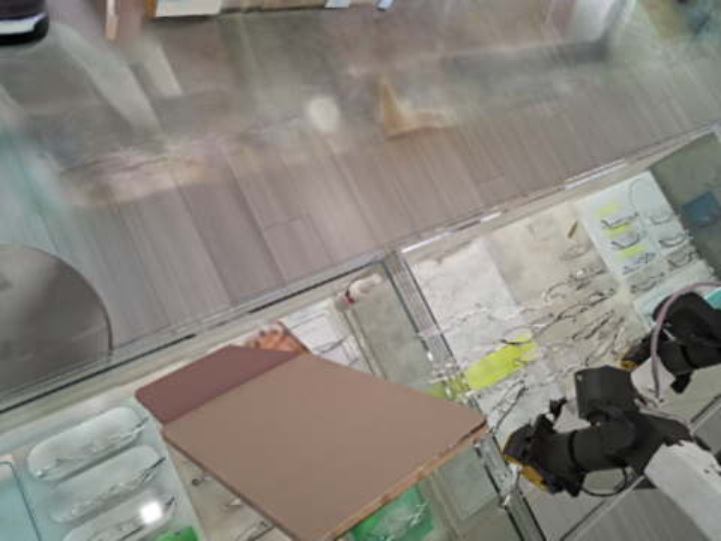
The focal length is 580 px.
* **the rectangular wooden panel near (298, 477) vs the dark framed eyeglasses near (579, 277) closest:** The rectangular wooden panel
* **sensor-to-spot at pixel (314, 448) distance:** 587 millimetres
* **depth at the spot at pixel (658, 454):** 648 millimetres
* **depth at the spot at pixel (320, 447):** 587 millimetres
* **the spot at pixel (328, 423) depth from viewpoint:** 625 millimetres
